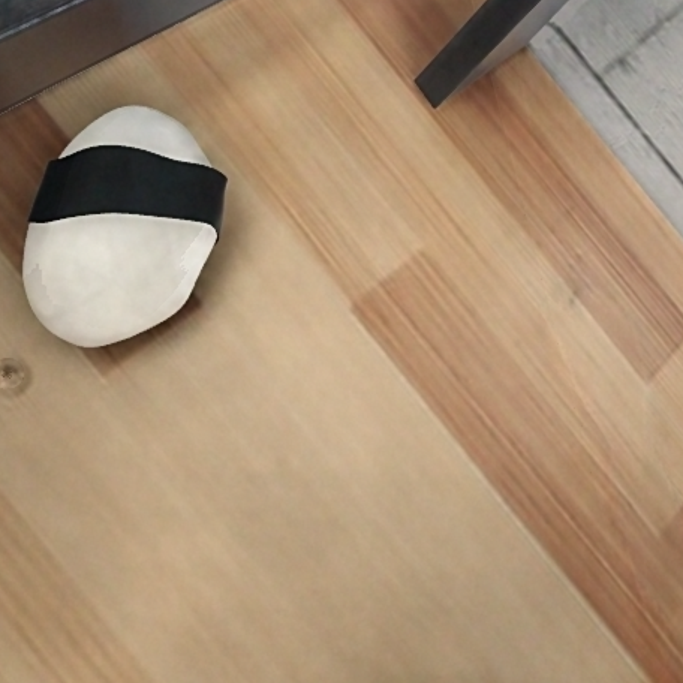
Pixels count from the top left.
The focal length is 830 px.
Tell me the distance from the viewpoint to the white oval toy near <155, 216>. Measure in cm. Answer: About 17.3 centimeters.
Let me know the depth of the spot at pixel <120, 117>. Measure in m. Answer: About 0.179 meters.
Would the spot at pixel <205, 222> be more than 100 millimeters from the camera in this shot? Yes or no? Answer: Yes.
